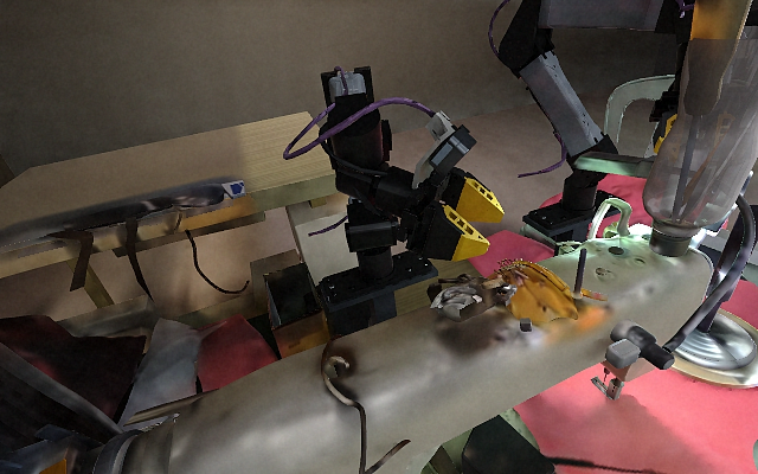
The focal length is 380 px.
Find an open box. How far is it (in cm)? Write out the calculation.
Pixel: (294, 327)
Opposite edges: (270, 317), (320, 300)
Size in pixels = √((320 - 270)² + (317 - 300)²) = 53 px
Real size ≈ 12.2 cm
Depth = focal length × real size / size in pixels = 380 × 12.2 / 53 = 87.5 cm
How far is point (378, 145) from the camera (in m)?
0.413
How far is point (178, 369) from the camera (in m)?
0.882
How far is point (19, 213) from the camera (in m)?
1.050
